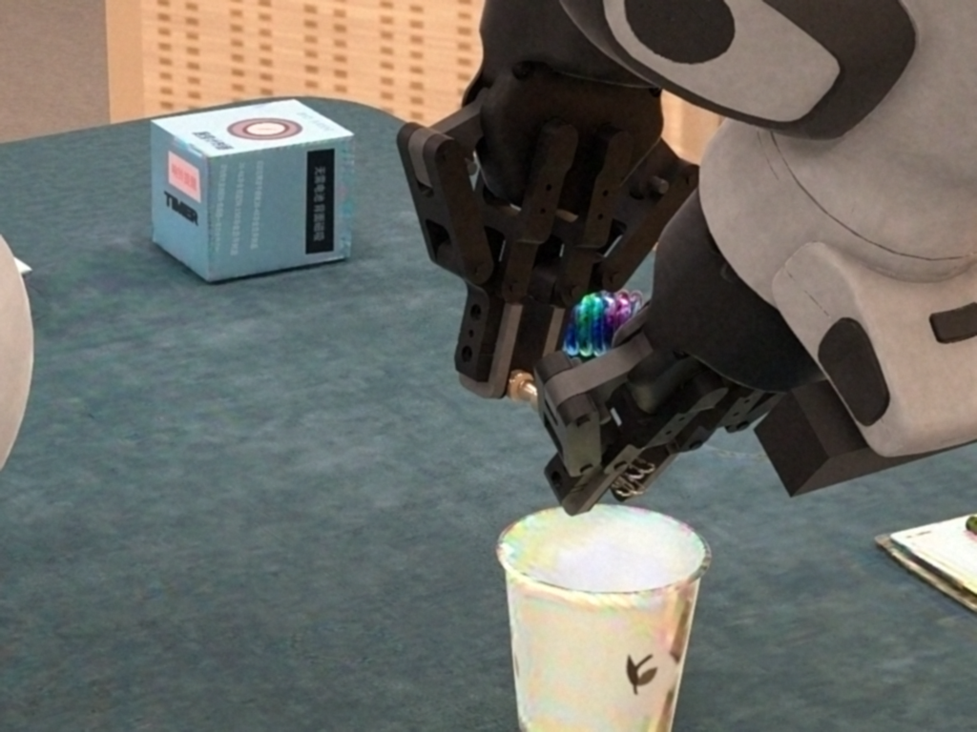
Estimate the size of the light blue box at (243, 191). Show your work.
Actual size ≈ 11.2 cm
Edges: (151, 205), (353, 175)
Apparent size = sqrt((353 - 151)^2 + (205 - 175)^2) = 204 px
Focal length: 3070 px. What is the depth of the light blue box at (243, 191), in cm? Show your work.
Distance from the camera = focal length * actual size / apparent size = 3070 * 11.2 / 204 = 168.5 cm
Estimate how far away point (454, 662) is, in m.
1.22
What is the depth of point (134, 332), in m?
1.54
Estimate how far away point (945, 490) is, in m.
1.39
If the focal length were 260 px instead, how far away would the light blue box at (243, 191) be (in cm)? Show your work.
Distance from the camera = focal length * actual size / apparent size = 260 * 11.2 / 204 = 14.3 cm
